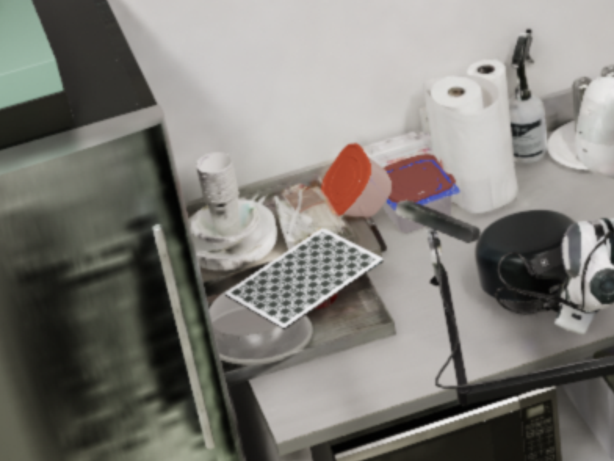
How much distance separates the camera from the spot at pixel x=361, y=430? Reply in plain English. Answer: I'd estimate 3.94 m.
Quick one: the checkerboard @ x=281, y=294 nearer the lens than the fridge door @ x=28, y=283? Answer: nope
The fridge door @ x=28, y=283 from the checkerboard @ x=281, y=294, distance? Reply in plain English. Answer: My estimate is 0.74 m.
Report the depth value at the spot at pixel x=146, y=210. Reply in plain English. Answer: 3.39 m from the camera.
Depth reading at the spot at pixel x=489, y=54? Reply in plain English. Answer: Maybe 4.35 m.
